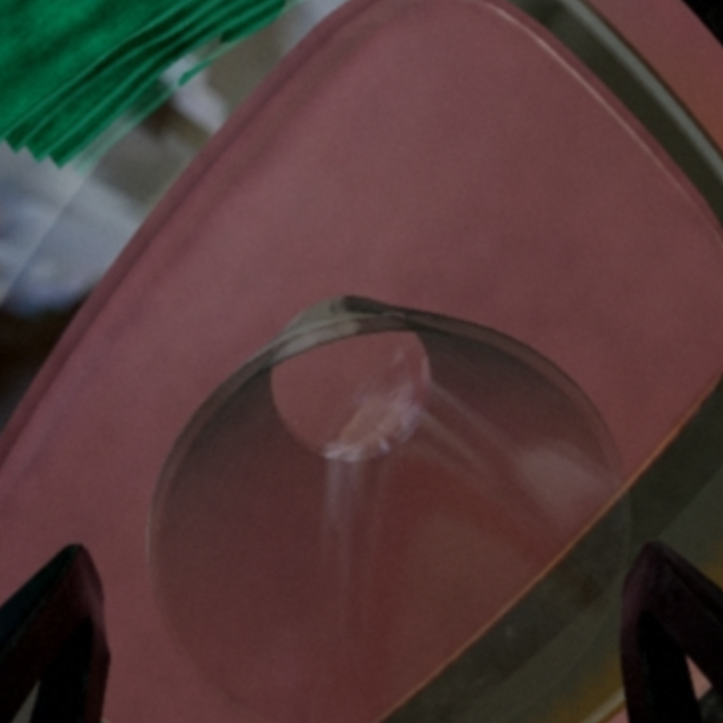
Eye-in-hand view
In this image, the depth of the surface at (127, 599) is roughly 0.21 m.
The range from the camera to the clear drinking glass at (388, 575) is 0.12 m.
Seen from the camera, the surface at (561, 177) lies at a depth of 0.20 m.
